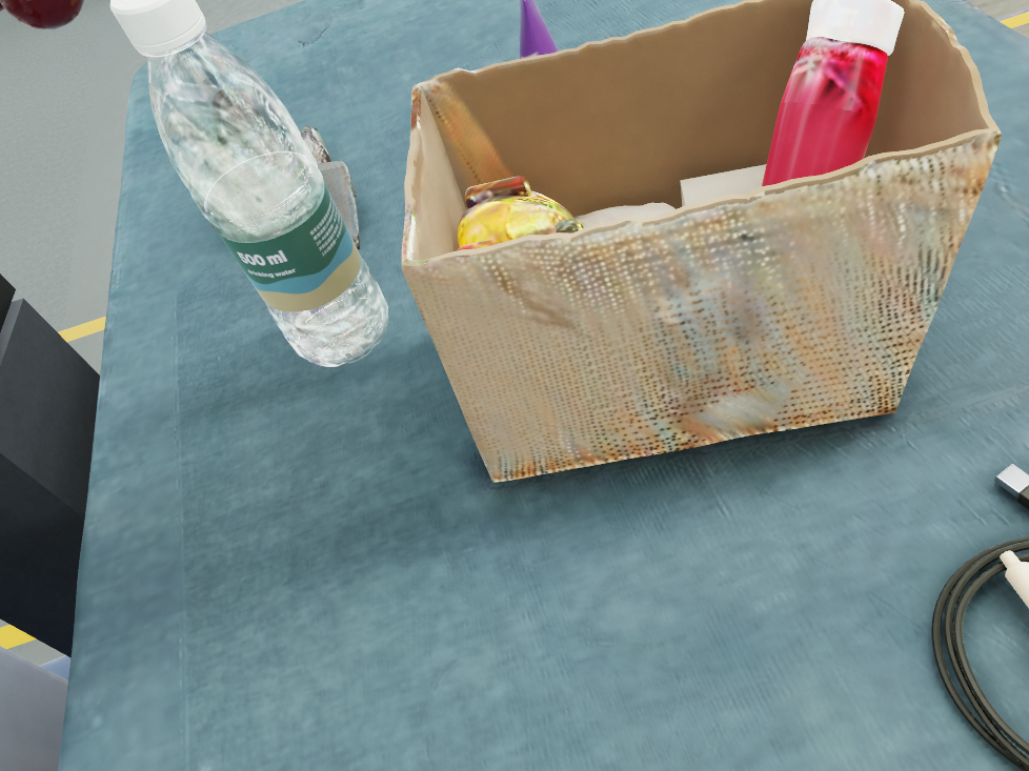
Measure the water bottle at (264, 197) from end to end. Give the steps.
Actual size ~ 19.2 cm
Endpoints: (178, 47), (357, 360)
Apparent size = sqrt((357 - 178)**2 + (360 - 47)**2) = 361 px
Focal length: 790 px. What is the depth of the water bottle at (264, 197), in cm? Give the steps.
Distance from the camera = focal length * actual size / apparent size = 790 * 19.2 / 361 = 42.0 cm
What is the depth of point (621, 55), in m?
0.375
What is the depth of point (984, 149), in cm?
28.4
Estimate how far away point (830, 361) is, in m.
0.364
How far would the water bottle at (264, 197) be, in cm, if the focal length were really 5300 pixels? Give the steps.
Distance from the camera = focal length * actual size / apparent size = 5300 * 19.2 / 361 = 281.9 cm
